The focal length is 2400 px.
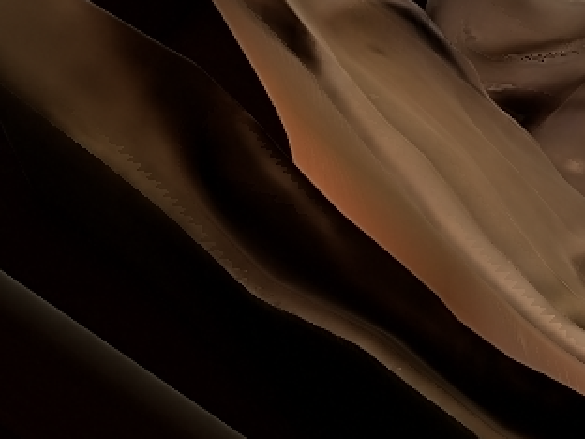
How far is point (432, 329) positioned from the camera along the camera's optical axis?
1054mm

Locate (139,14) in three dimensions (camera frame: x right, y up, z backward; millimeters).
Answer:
(-83, 112, -1312)

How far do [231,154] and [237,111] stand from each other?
0.068 feet

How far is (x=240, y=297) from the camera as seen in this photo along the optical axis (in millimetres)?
1111

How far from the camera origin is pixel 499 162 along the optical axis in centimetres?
106.4

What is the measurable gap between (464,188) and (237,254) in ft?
0.361

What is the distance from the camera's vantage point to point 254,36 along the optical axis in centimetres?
107.0

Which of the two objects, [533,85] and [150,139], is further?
[533,85]

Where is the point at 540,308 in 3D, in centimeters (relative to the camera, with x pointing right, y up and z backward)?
(10.2, -3.7, -99.0)

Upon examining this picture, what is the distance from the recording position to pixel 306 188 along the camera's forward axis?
1093 mm

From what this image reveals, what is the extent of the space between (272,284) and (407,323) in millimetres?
62

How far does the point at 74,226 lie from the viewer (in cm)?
127.0

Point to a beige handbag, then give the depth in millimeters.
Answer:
[434, 263], 1107 millimeters

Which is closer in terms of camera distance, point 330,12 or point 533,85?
point 330,12

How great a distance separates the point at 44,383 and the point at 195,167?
162 mm

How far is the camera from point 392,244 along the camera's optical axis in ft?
3.721

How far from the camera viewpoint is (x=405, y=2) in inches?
44.43
